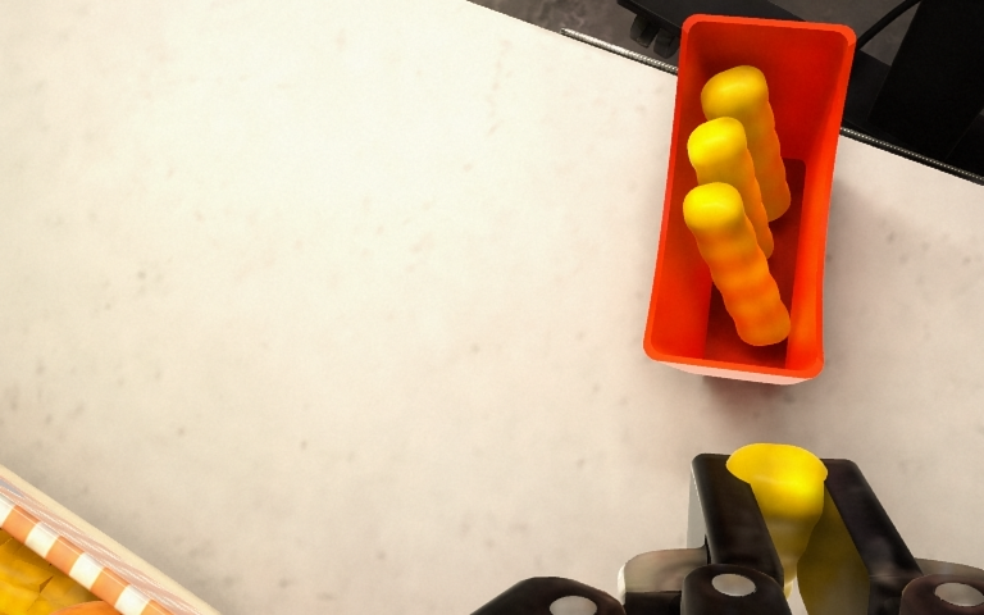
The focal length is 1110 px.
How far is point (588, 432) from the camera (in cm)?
29.0
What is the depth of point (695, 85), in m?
0.252
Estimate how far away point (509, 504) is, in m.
0.289
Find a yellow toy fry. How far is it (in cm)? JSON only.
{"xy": [707, 213], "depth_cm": 24.3}
